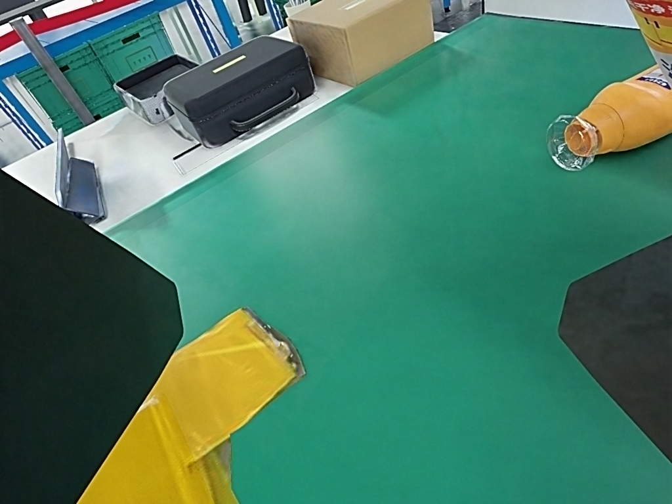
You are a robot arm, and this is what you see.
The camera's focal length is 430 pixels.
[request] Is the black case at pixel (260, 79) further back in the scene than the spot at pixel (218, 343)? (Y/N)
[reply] Y.
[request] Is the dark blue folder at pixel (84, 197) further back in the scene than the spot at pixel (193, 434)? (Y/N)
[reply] Y.
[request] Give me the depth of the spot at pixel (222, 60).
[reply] 87.5 centimeters.
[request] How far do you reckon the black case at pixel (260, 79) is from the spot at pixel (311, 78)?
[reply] 11.3 centimeters.
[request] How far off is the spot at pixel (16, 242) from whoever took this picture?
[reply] 4.2 centimeters.
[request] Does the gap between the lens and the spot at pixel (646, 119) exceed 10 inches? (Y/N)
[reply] Y.
